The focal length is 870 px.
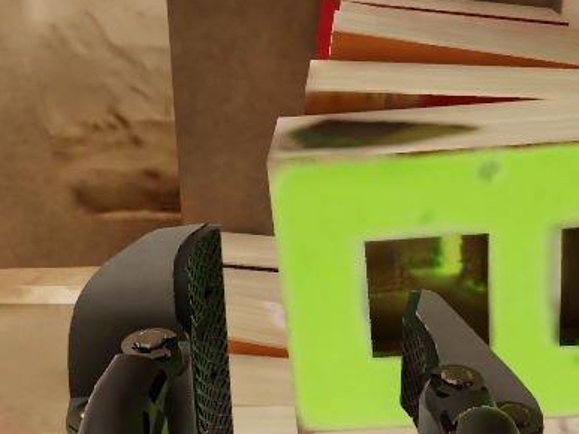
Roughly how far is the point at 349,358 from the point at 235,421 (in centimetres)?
10.4

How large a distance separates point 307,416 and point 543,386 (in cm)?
6.6

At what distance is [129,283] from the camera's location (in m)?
0.150

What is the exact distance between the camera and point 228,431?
18.3cm

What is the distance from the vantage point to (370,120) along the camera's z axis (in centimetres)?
24.0

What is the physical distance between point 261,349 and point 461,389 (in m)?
0.235

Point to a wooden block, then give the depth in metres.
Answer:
(392, 38), 0.278 metres

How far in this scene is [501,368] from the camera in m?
0.156

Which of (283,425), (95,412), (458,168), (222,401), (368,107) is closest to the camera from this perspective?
(95,412)

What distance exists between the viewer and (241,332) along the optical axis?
0.374 metres

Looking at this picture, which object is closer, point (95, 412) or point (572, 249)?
point (95, 412)

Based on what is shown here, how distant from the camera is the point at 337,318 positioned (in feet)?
0.762

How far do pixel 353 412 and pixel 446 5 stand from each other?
8.71 inches

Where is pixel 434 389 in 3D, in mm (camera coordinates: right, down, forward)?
(23, 28, 140)

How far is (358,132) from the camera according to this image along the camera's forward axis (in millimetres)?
231

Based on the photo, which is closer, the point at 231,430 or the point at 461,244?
the point at 231,430

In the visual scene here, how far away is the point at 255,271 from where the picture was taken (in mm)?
437

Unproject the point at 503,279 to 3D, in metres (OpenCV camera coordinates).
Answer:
(0.056, 0.016, 0.225)
